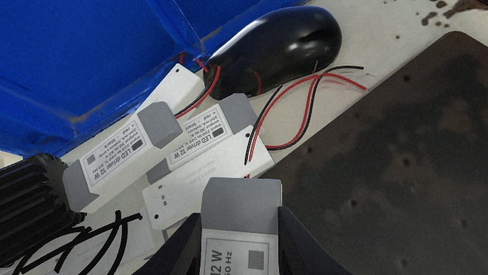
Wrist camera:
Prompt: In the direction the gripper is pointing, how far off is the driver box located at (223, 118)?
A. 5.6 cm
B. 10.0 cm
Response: B

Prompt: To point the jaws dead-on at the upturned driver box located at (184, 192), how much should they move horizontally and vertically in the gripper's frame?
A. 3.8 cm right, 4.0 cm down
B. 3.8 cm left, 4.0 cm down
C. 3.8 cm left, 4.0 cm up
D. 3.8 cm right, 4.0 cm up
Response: B

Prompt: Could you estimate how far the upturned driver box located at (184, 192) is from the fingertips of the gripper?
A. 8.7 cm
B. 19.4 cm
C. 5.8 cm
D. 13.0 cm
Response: A

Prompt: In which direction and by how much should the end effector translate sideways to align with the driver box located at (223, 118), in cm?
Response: 1.3 cm left

